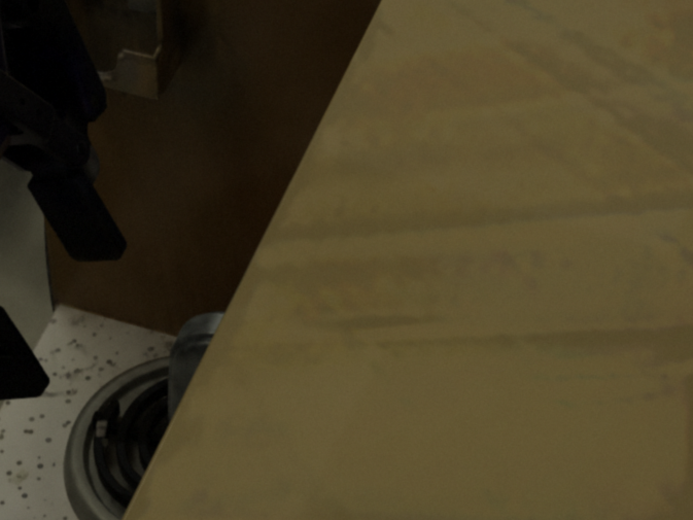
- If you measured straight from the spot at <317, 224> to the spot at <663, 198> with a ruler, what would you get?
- Around 112 mm.
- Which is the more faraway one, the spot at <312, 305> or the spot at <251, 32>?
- The spot at <251, 32>.
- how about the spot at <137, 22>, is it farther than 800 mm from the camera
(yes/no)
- Yes.
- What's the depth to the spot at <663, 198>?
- Around 707 mm.
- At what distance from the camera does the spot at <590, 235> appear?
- Around 695 mm.
